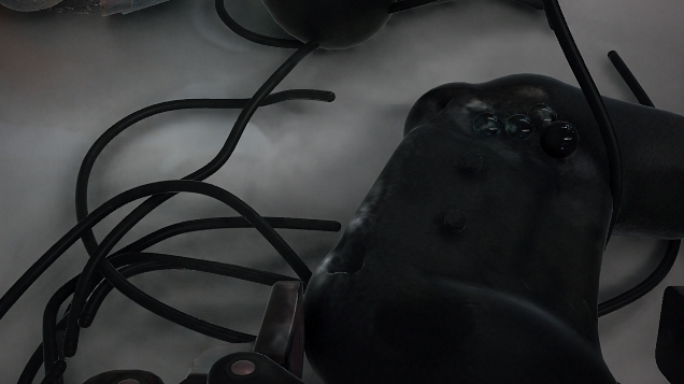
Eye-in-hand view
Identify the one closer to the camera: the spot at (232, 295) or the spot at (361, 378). The spot at (361, 378).
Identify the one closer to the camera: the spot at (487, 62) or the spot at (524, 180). The spot at (524, 180).
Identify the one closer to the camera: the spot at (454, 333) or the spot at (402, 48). The spot at (454, 333).
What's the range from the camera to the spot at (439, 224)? Approx. 16.7 cm.
